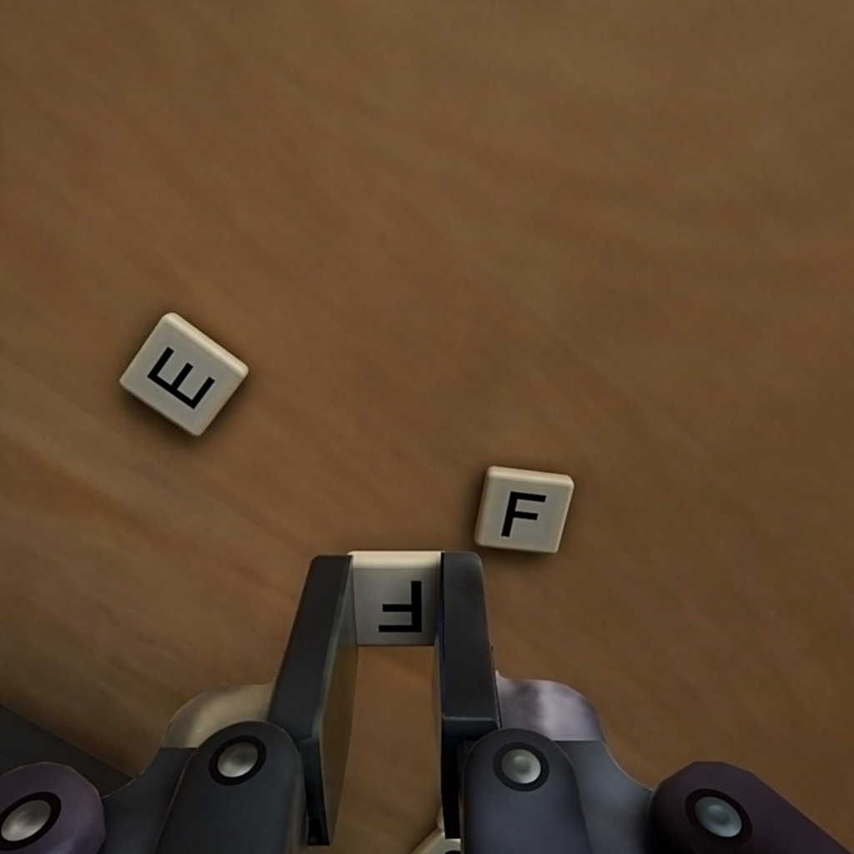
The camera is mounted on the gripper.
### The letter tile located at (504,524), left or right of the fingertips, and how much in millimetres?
22 millimetres to the right

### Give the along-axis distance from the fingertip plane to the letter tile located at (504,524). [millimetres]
27 millimetres

